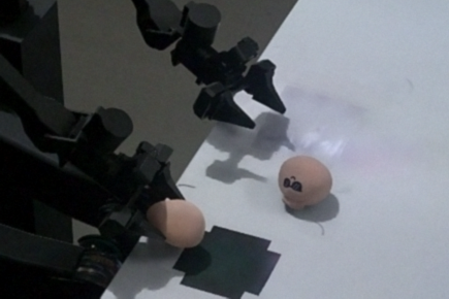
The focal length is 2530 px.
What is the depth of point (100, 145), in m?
4.063
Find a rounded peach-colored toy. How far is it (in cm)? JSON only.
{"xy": [310, 180], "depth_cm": 422.2}
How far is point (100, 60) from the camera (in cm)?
572.9
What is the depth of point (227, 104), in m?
4.279
